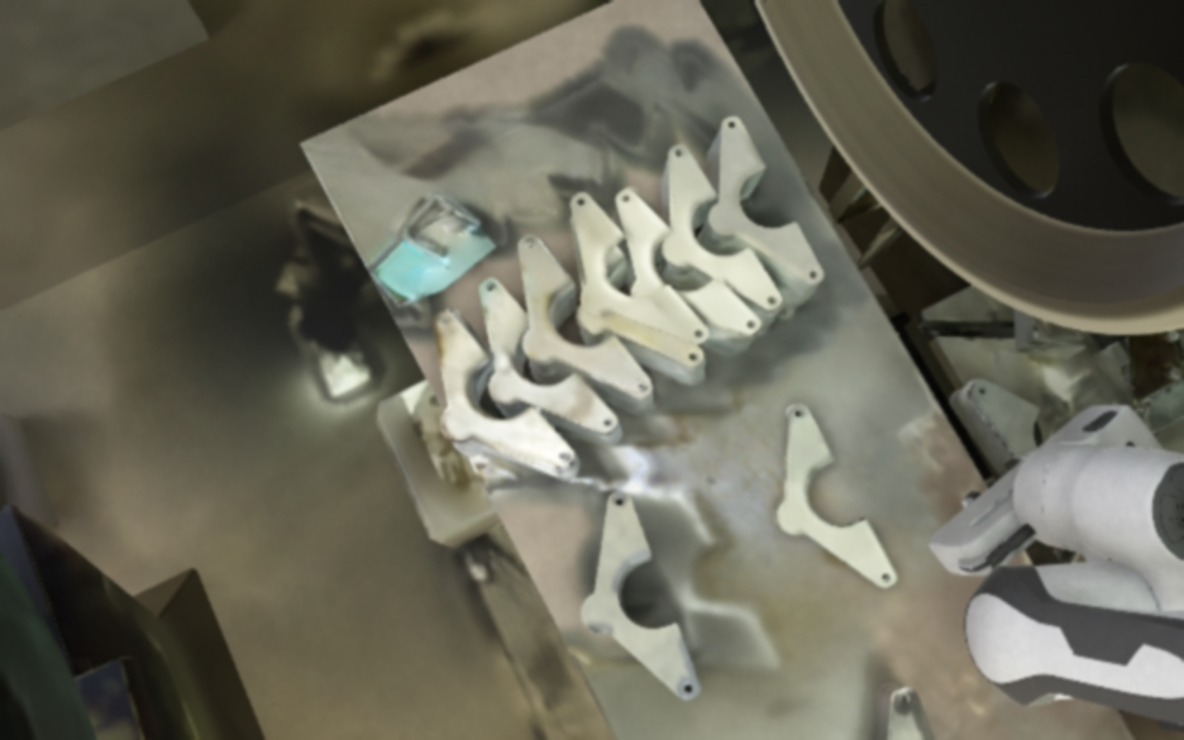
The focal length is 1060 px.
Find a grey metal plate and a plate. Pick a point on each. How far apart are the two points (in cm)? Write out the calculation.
Grey metal plate: at (1016, 431), depth ≈ 104.8 cm
Plate: at (650, 283), depth ≈ 106.0 cm
Difference across the image ≈ 39.2 cm
Depth difference = 106.0 − 104.8 = 1.2 cm
Straight-line distance = √(difference across the image² + depth difference²) = √(39.2² + 1.2²) = 39.2 cm
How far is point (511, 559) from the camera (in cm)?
185.3
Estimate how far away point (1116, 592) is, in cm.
75.1
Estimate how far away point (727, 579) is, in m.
1.050
